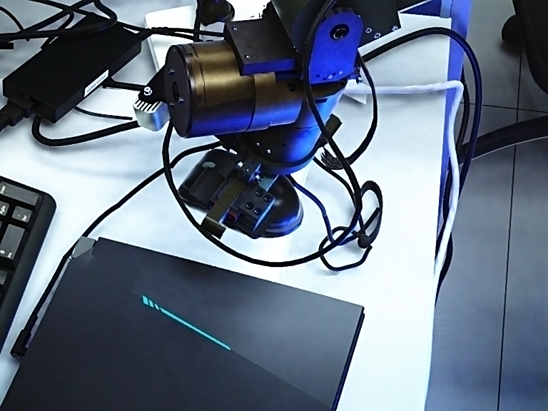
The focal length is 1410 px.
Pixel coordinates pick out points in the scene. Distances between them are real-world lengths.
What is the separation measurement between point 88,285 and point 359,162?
1.024 ft

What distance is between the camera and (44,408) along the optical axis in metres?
1.02

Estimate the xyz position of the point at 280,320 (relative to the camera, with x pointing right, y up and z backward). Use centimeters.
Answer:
(0.5, -8.8, -107.9)

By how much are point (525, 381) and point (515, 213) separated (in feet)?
1.00

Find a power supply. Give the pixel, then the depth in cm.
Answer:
(76, 70), 124.6 cm

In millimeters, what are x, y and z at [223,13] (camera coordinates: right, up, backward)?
(-48, 183, -1349)

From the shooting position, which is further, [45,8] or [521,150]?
[521,150]

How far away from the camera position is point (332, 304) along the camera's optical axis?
3.582ft

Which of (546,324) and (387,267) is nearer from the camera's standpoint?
(387,267)

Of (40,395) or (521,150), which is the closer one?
(40,395)

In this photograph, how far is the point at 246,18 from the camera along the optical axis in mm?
1364

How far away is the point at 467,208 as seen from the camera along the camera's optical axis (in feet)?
7.25

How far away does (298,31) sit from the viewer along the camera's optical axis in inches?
34.16

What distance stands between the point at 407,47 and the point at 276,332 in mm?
417

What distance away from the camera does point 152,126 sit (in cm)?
101.6

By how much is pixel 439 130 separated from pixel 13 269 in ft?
1.39

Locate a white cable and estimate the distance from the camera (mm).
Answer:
(437, 270), 1369 mm

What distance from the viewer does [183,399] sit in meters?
1.03

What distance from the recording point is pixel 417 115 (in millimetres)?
1323
